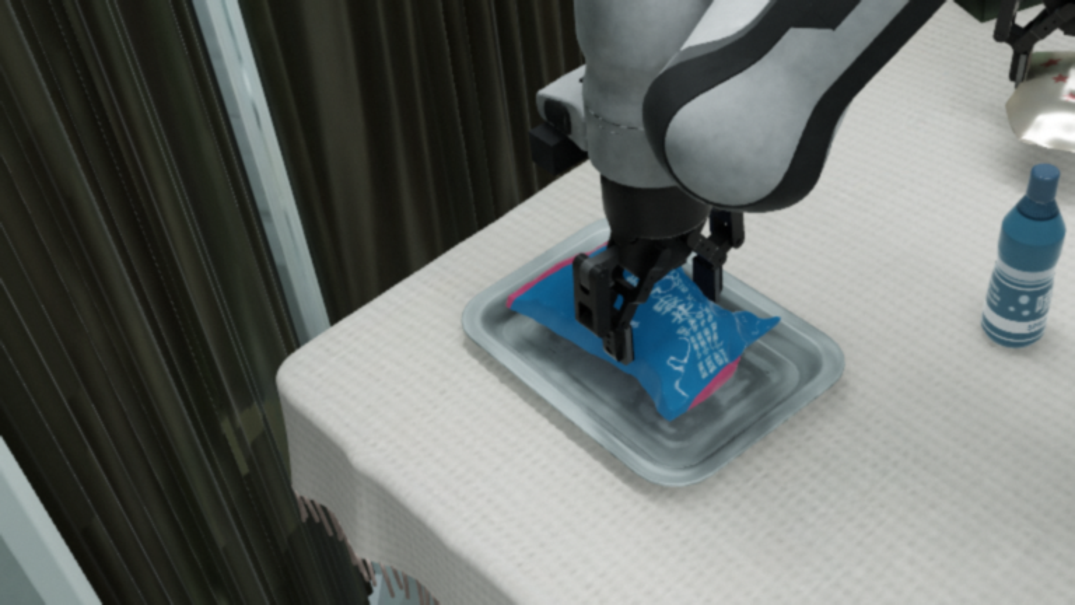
[request] How much jaw opening does the blue bottle at [1011, 322] require?
(A) 4 centimetres
(B) 7 centimetres
(C) 10 centimetres
[reply] A
[request] Estimate depth: the blue bottle at [1011, 322].
(A) 93 centimetres
(B) 320 centimetres
(C) 173 centimetres
[reply] A
